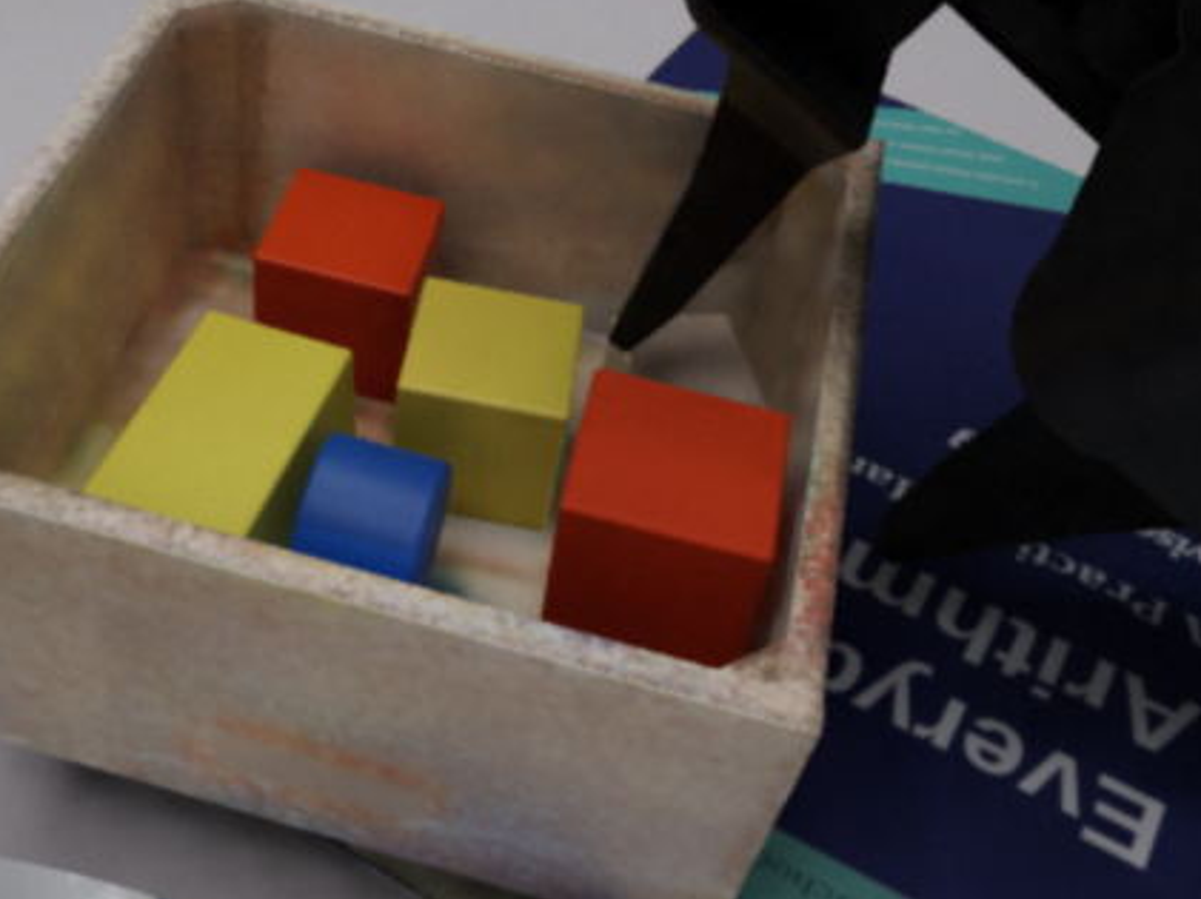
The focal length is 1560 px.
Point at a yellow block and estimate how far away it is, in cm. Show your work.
Position in the image: (512, 361)
Opposite edges: (461, 516), (504, 291)
Size in the image = sqrt((504 - 461)**2 + (516 - 291)**2) = 229 px
True size ~ 4.1 cm
Distance = focal length * true size / size in the image = 1560 * 4.1 / 229 = 27.9 cm
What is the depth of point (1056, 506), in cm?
24.4
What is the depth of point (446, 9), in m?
0.48
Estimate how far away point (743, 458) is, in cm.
21.8
